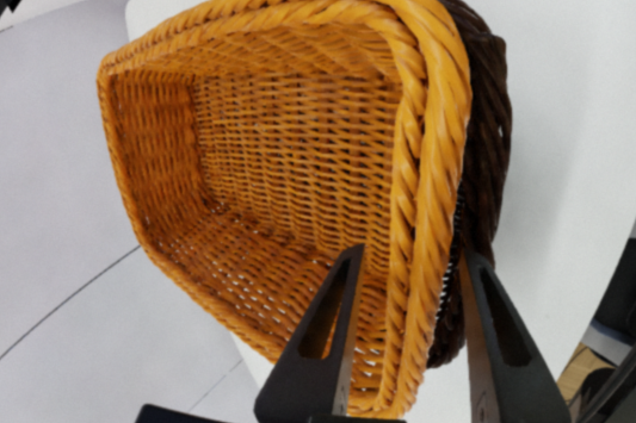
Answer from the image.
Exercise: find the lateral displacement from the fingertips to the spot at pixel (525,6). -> right 6.0cm
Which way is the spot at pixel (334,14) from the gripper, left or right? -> left
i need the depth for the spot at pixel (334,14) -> approx. 7.9cm
